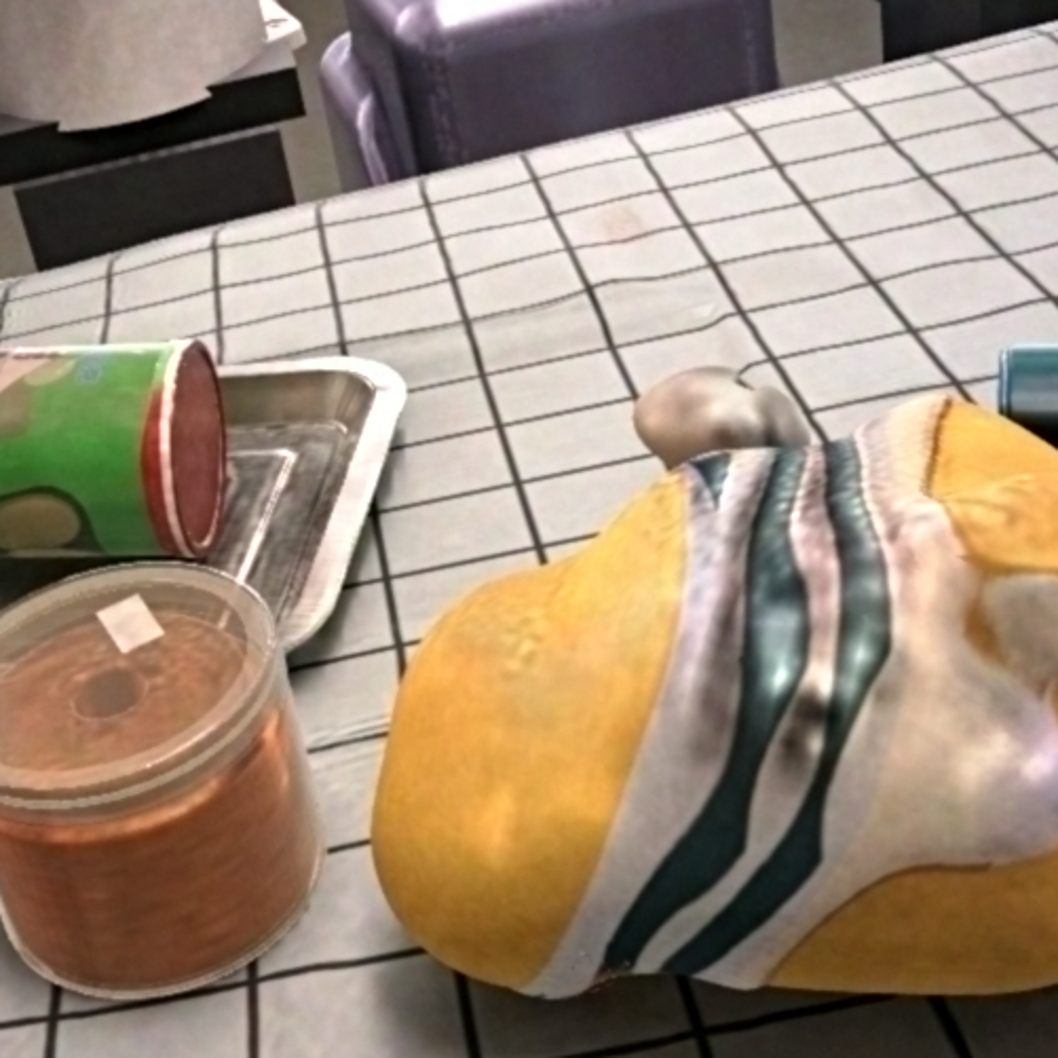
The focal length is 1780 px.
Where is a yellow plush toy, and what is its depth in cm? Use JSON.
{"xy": [569, 744], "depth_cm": 33.3}
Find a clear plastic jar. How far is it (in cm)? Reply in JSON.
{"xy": [191, 928], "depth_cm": 39.8}
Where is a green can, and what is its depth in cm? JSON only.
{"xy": [43, 488], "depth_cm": 53.2}
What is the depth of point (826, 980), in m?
0.331
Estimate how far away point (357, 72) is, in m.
1.088
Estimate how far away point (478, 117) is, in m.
0.955
